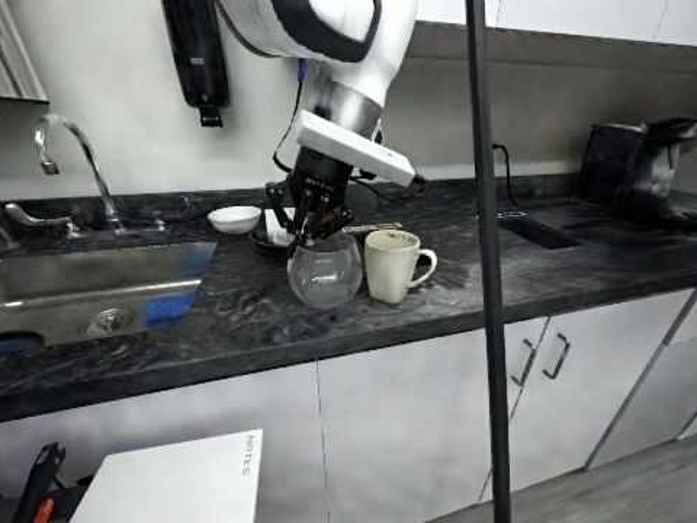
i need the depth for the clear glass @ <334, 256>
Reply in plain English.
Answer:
It's roughly 0.396m from the lens.
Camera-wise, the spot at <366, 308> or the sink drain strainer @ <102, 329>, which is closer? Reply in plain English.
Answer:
Looks like the spot at <366, 308>.
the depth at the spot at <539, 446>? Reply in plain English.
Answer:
It's roughly 0.790m from the lens.
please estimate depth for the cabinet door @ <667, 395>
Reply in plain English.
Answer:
Estimated at 0.831m.
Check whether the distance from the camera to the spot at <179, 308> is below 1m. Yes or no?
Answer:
yes
